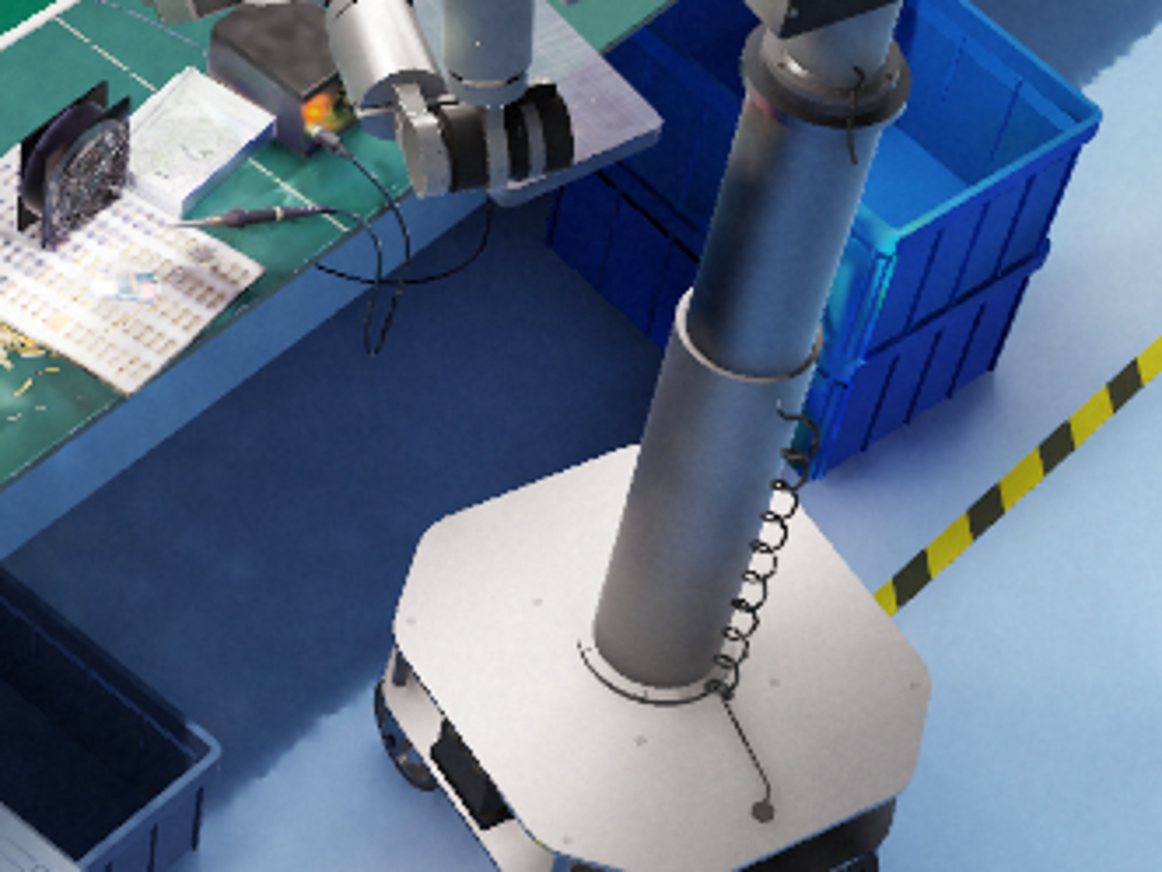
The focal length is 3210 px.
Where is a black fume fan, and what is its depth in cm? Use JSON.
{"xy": [92, 141], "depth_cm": 346.3}
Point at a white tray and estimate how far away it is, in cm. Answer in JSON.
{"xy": [253, 124], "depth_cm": 369.3}
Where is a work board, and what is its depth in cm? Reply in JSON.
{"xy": [183, 295], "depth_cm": 352.3}
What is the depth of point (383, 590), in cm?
433.7
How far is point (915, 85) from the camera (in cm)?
455.7
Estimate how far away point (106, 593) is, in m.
4.28
